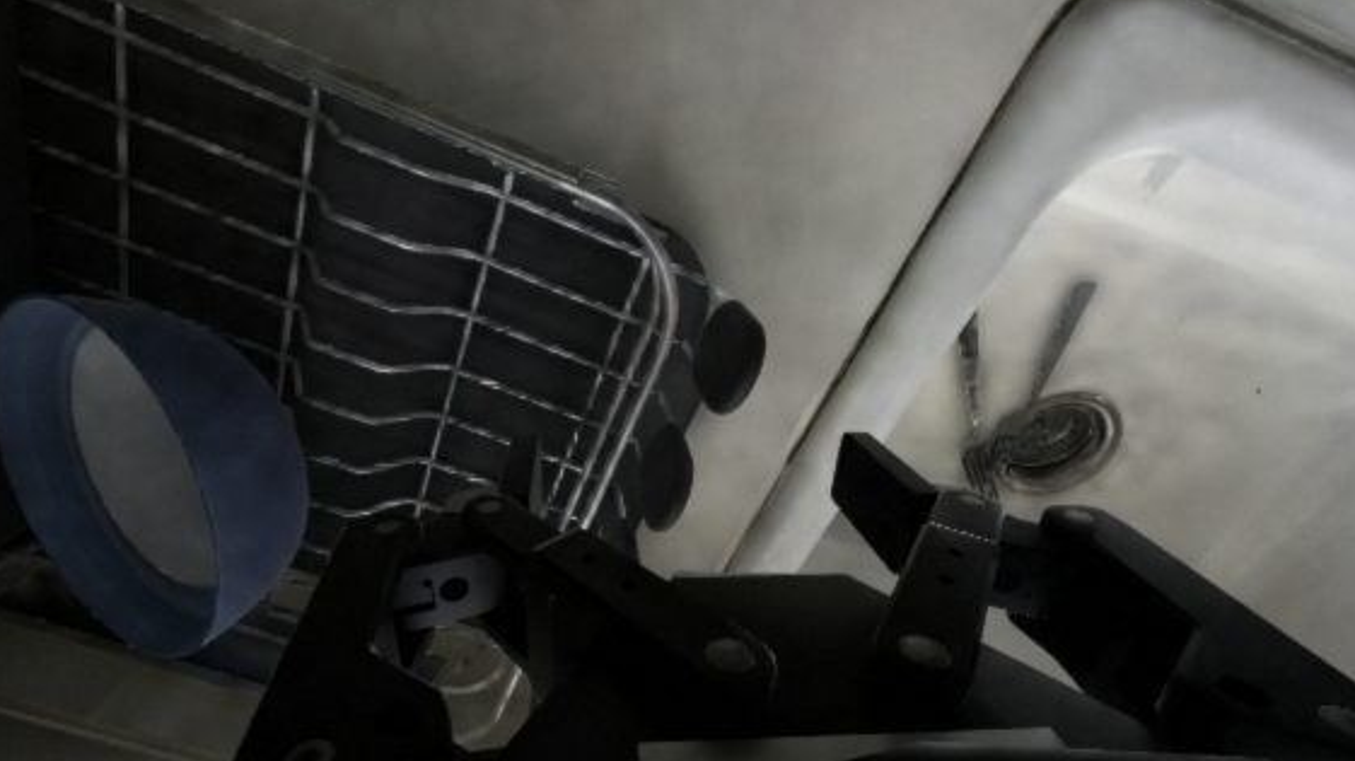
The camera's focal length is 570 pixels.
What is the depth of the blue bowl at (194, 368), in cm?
24.0
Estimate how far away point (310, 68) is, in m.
0.18
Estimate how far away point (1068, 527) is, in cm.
10.8
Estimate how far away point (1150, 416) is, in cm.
53.2
